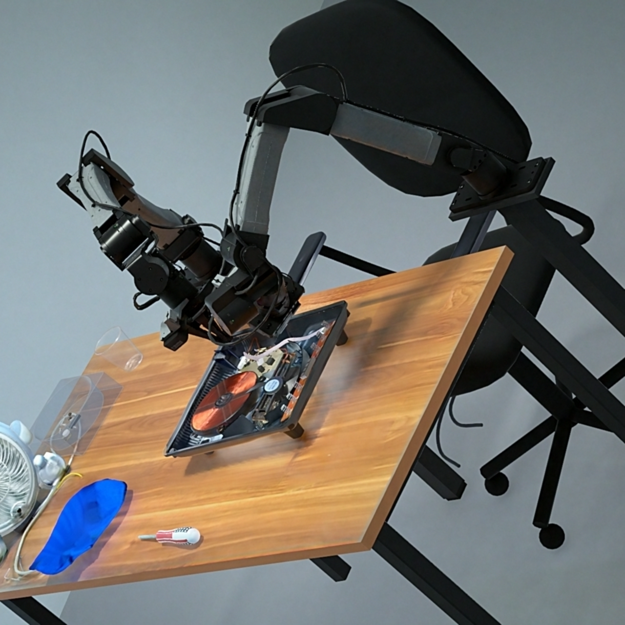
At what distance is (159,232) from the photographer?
4.583 m

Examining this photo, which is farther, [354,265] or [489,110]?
[354,265]

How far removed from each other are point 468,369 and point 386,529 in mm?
688

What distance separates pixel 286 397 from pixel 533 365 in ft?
2.494

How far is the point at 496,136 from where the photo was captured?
14.939 feet

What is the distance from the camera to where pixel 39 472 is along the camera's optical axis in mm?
4593

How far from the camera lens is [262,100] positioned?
3895mm

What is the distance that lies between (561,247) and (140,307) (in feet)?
2.381

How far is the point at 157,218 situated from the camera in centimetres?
455.2

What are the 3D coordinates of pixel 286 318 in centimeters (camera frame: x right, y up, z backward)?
(-4.3, -1.0, -407.9)

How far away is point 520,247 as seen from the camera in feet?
14.968

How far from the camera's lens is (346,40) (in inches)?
177.30

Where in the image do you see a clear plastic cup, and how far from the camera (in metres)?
[123,350], 4.691 metres

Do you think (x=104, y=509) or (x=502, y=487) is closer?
(x=104, y=509)

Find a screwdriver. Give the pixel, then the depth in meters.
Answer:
(187, 538), 4.060 meters

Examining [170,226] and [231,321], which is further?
[170,226]

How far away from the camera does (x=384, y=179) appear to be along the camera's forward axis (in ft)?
15.749

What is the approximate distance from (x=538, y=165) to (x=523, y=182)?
0.039 meters

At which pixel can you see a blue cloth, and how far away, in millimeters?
(82,532), 4326 millimeters

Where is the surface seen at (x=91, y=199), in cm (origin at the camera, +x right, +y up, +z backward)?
(-38.5, 19.6, -427.9)
